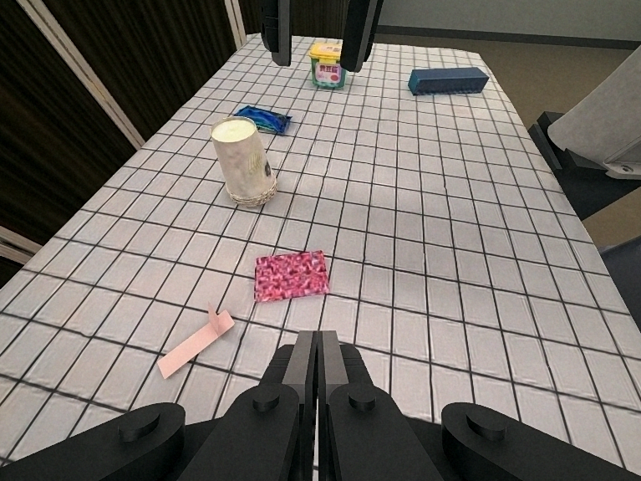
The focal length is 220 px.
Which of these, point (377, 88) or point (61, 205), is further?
point (61, 205)

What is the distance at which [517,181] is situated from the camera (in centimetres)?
35.1

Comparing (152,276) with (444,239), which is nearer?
(152,276)

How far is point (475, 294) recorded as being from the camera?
253 mm

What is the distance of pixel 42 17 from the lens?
55.3 centimetres

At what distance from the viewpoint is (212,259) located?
273mm

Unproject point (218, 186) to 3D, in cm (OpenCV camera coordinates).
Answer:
(-15.8, -8.5, 33.9)

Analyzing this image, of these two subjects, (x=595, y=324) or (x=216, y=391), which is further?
(x=595, y=324)

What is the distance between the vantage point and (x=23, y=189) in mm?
520

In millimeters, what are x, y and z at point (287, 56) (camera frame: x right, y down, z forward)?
(-20, -111, 132)

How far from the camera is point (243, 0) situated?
77.1 centimetres

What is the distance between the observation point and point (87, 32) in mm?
618

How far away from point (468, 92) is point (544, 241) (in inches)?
15.81

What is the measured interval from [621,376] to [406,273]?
0.214m

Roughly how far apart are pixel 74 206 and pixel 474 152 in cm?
101.4

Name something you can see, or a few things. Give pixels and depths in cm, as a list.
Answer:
- blue box [427, 89]: 48.6 cm
- pink patterned card [303, 279]: 25.6 cm
- pink paper strip [202, 339]: 22.2 cm
- blue packet [280, 126]: 41.1 cm
- green container [337, 74]: 48.7 cm

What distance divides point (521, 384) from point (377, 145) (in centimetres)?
37.4

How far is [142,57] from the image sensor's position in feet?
2.351
